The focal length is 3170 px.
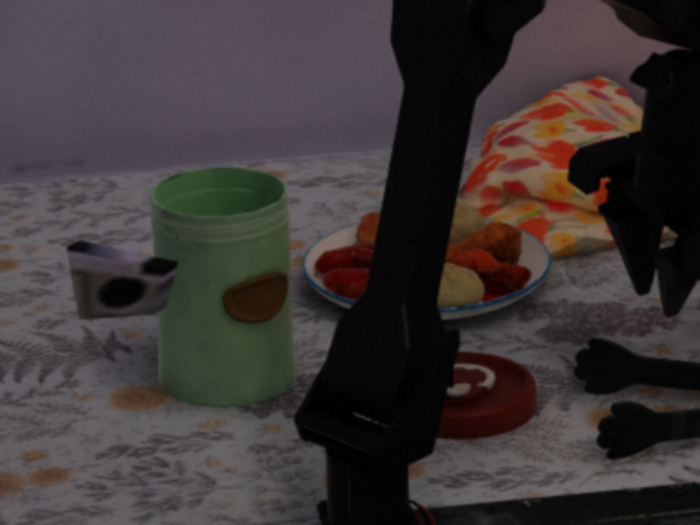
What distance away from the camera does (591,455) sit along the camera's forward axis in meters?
2.34

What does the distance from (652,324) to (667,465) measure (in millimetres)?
253

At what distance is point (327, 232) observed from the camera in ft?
9.02

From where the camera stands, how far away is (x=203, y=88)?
9.565 ft

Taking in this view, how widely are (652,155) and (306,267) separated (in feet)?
1.25

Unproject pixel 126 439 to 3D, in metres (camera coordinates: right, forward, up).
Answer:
(-0.168, 2.385, -0.133)

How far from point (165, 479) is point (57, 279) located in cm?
39.4

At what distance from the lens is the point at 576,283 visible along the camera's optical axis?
2633 mm

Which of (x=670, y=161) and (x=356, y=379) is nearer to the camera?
(x=356, y=379)

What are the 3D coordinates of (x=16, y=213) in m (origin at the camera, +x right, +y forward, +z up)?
(-0.295, 2.811, 0.043)

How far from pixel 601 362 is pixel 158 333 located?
0.34 meters

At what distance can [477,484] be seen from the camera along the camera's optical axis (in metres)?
2.30

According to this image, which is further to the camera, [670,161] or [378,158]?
[378,158]

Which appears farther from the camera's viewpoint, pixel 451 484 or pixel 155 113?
pixel 155 113

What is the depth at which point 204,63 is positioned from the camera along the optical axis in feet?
9.54

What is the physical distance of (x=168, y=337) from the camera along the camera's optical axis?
2.43 metres

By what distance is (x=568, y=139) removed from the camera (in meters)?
2.78
